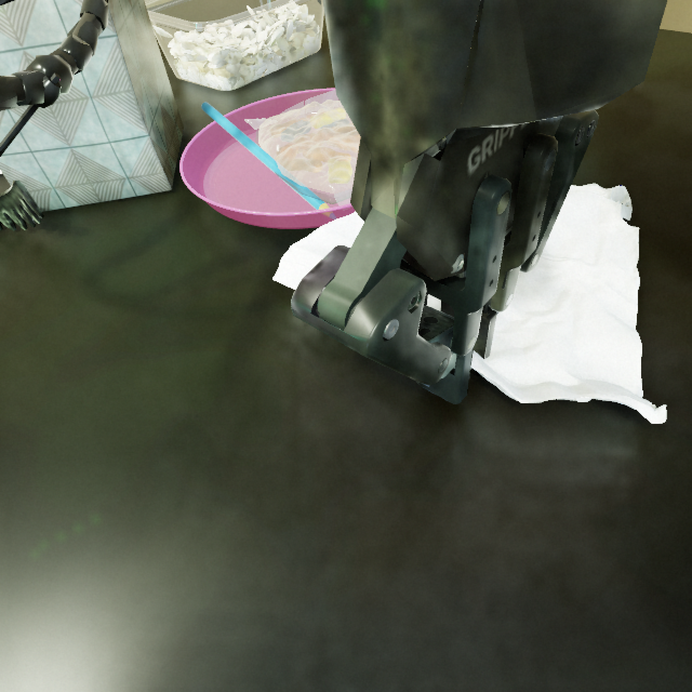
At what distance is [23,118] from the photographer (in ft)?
0.673

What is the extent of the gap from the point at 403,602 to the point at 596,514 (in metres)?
0.077

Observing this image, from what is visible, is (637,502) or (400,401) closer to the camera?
(637,502)

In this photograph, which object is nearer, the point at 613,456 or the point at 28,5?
the point at 613,456

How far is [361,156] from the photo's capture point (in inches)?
4.58

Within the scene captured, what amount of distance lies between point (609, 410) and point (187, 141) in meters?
0.387

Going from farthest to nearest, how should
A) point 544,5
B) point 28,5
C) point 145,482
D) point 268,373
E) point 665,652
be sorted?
point 28,5
point 268,373
point 145,482
point 665,652
point 544,5

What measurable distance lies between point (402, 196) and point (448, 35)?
0.105 ft

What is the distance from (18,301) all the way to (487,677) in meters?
0.309

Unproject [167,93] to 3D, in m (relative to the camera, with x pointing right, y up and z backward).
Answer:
(-0.145, 0.205, -0.392)

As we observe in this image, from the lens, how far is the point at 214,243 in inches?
12.31

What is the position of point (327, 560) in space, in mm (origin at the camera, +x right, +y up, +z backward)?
(-7, -77, -174)

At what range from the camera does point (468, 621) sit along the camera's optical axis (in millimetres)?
157

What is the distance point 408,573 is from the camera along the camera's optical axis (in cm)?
16.9

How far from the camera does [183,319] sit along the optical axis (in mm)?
267

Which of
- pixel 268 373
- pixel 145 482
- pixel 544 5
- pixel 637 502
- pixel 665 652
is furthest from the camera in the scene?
pixel 268 373

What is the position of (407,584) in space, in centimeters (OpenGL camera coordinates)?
(2.1, -8.2, -16.6)

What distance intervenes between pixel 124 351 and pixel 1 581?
0.371 ft

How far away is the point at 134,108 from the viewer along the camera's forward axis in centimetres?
31.4

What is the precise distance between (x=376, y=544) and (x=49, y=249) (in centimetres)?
29.4

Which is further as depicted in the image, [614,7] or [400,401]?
[400,401]

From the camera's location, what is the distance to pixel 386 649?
0.506 ft

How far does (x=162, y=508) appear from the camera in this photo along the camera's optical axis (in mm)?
194
